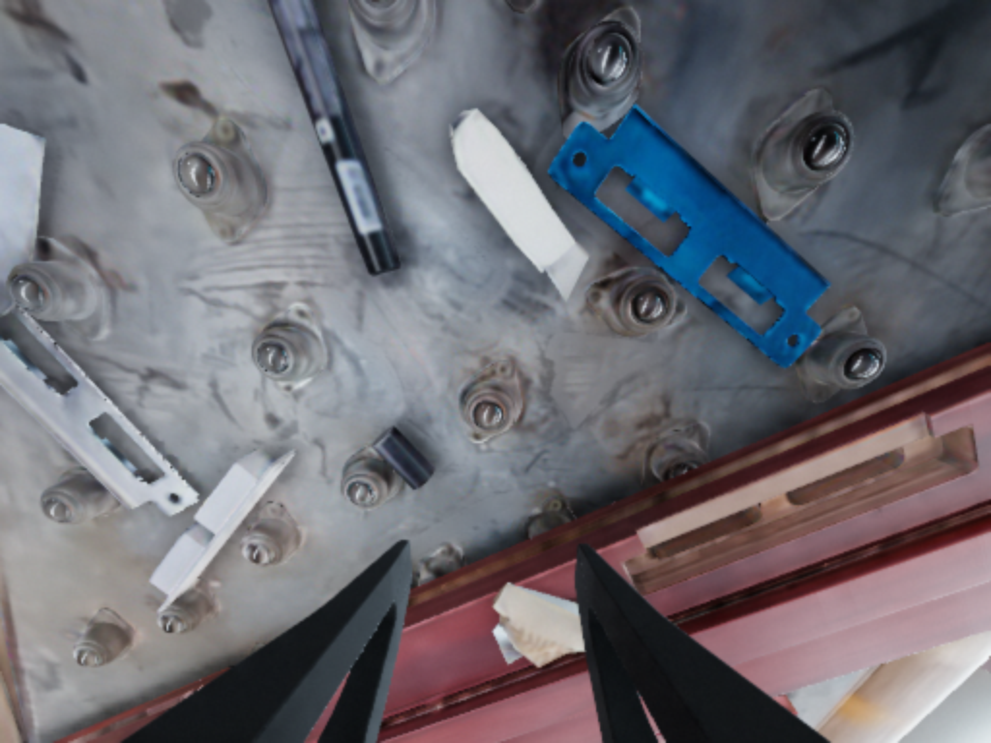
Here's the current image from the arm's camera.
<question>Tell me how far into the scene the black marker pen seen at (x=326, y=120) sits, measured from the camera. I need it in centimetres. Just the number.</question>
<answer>12.2</answer>
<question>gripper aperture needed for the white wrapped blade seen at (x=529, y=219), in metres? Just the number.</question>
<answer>0.021</answer>
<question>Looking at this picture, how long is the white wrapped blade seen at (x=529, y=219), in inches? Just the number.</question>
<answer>3.1</answer>
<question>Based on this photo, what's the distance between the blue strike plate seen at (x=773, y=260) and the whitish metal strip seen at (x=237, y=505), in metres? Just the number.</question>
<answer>0.278</answer>
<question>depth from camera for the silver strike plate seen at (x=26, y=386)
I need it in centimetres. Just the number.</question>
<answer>16.7</answer>
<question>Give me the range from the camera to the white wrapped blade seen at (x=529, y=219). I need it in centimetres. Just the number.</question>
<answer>14.1</answer>
